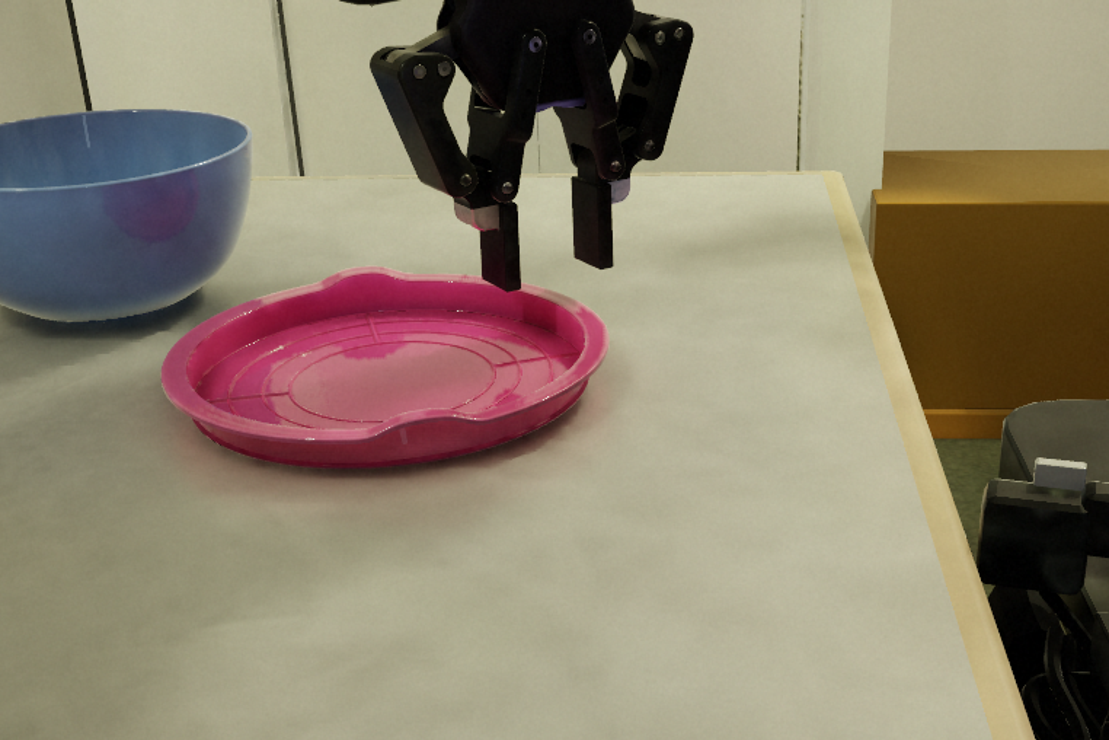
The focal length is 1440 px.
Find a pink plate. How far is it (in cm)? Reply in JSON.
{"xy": [478, 373], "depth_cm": 58.6}
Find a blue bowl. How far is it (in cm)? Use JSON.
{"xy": [83, 211], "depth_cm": 59.5}
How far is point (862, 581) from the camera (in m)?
0.437
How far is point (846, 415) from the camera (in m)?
0.547
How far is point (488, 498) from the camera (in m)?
0.491
